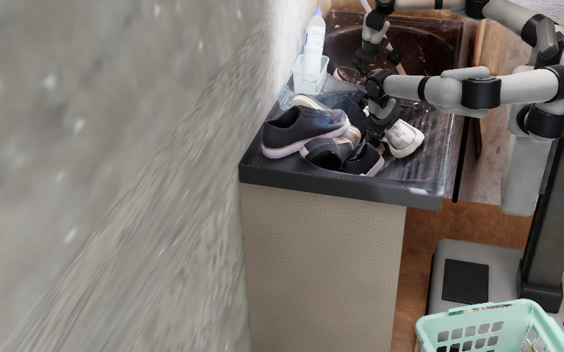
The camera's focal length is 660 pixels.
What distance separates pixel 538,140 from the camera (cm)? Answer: I'd say 168cm.
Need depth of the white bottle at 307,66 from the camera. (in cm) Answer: About 207cm from the camera.
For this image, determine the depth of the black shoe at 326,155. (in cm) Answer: 190cm or so.
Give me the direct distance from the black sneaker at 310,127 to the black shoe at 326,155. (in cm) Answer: Around 14cm, point to point.
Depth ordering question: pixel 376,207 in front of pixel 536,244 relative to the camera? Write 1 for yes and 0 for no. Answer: 1
